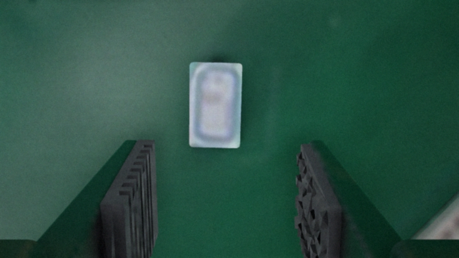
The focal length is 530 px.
**Tell me which way, left or right, the TCP should go for the surface at (x=21, y=209).
Options: right | left**
left

**left/right distance from the fingertips to the surface at (x=190, y=37)
Use cm.**
Left 1.0 centimetres.

**Is the arm lined up on the surface at (x=115, y=39), give or take 2.7 centimetres?
Options: Yes | No**
No

